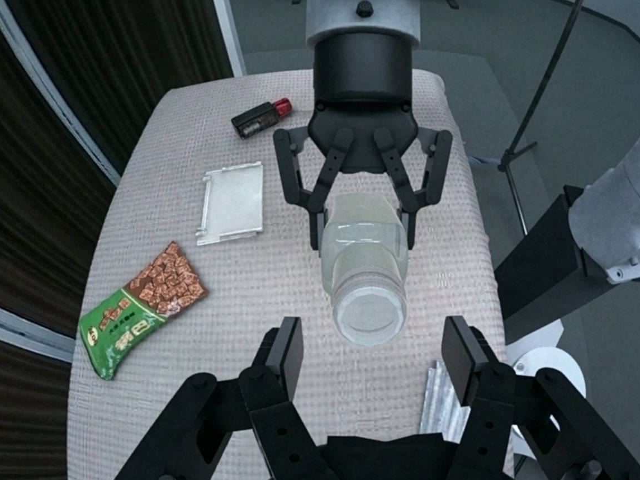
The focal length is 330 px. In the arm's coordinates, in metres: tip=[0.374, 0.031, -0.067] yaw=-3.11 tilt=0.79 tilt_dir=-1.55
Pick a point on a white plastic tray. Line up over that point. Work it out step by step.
White plastic tray: at (224, 215)
Where the gripper would land: (372, 341)
Offset right in the picture ≈ -0.197 m
Offset up in the picture ≈ 0.220 m
Picture right, in the arm's axes = (cos(yaw), sin(yaw)) = (cos(-3.11), sin(-3.11)) = (-1.000, -0.032)
Picture up, in the arm's axes = (-sin(yaw), cos(yaw)) = (0.032, -1.000)
Move = offset right · picture right + offset up · picture up = -0.197 · (-1.000, -0.032) + 0.220 · (0.032, -1.000) = (0.204, -0.214) m
Goal = tip + move = (0.374, 0.031) + (0.204, -0.214) = (0.578, -0.183) m
Length of the move = √(0.204² + (-0.214)²) = 0.296 m
Lined up already (within 0.02 m)? 0.296 ≥ 0.02, so no
